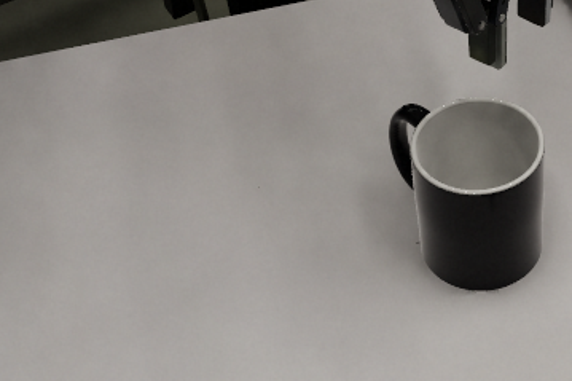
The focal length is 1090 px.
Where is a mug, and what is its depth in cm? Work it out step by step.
Position in the image: (489, 247)
Endpoints: (466, 97), (466, 289)
Span in the image = 289 − 97 = 192 px
Physical span ≈ 12.4 cm
Depth = focal length × physical span ÷ span in the image = 1090 × 12.4 ÷ 192 = 70.4 cm
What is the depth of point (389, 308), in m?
0.710
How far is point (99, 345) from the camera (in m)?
0.708
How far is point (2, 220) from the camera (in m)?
0.786
